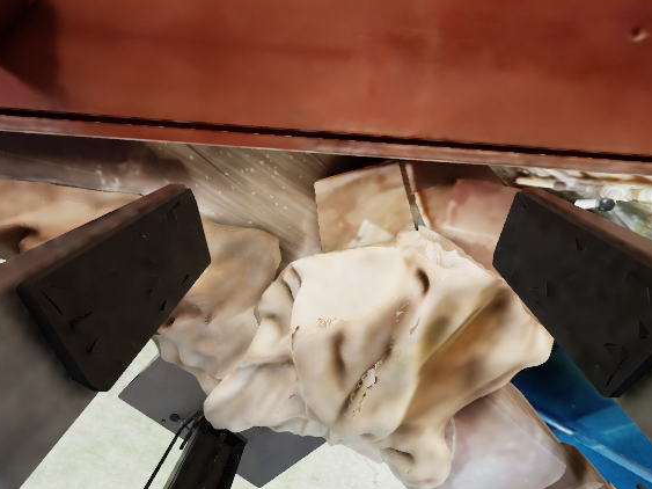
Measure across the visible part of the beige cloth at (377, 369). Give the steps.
True size: about 13.7 cm
Endpoints: (273, 281), (445, 427)
Apparent size = sqrt((445 - 273)^2 + (427 - 281)^2) = 226 px
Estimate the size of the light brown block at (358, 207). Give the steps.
True size: about 6.1 cm
Endpoints: (318, 218), (406, 196)
Apparent size = sqrt((406 - 318)^2 + (218 - 196)^2) = 91 px
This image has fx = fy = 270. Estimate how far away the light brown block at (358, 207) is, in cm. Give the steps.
Distance = focal length * true size / apparent size = 270 * 6.1 / 91 = 18.1 cm
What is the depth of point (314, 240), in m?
0.211
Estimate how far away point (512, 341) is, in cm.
15.6
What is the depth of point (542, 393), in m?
0.856
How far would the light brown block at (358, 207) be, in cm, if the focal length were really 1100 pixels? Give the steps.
Distance = focal length * true size / apparent size = 1100 * 6.1 / 91 = 73.7 cm
